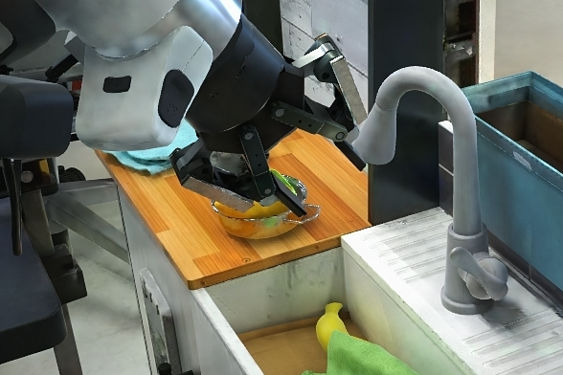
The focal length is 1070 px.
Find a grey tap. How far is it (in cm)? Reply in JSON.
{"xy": [492, 276], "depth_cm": 89.7}
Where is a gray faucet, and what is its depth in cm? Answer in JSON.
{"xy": [383, 135], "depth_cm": 93.6}
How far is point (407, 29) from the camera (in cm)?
101.9
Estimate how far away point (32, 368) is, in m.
1.871
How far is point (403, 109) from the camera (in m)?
1.056
